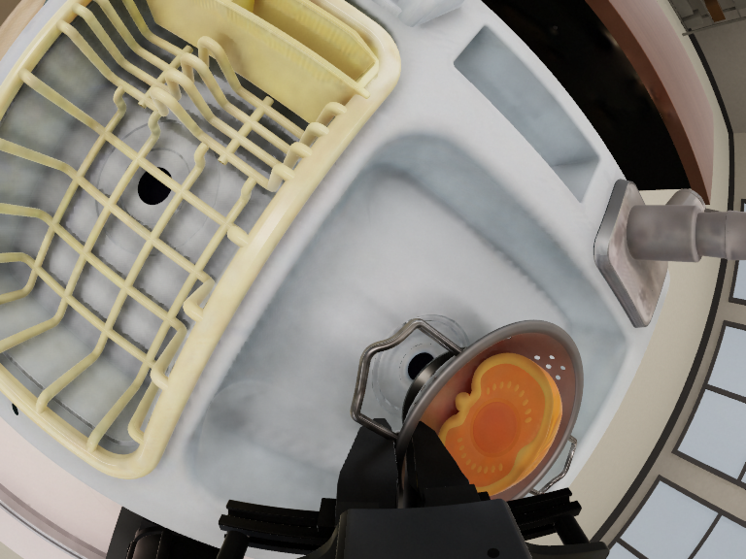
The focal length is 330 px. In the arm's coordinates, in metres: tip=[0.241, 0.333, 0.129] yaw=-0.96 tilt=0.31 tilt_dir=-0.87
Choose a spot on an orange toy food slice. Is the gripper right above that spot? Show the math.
Orange toy food slice: at (510, 394)
Spot straight below the gripper: (352, 380)
Gap right in the picture ~ 0.046 m
Gap up in the picture ~ 0.017 m, ignoring height (the point only appears below the landing spot because of the viewpoint)
Picture right, in the arm's axes = (cos(yaw), sin(yaw)) = (cos(-0.96), sin(-0.96)) = (0.574, -0.819)
Picture up, in the arm's axes = (-sin(yaw), cos(yaw)) = (0.819, 0.574)
Move = gap right * picture right + gap up * picture up = 0.046 * (0.574, -0.819) + 0.017 * (0.819, 0.574) = (0.040, -0.028) m
Target = tip + move = (0.241, 0.333) + (0.040, -0.028) = (0.281, 0.305) m
Length of the move = sqrt(0.040**2 + (-0.028)**2) = 0.049 m
Lined up (within 0.02 m)? 0.049 >= 0.02, so no
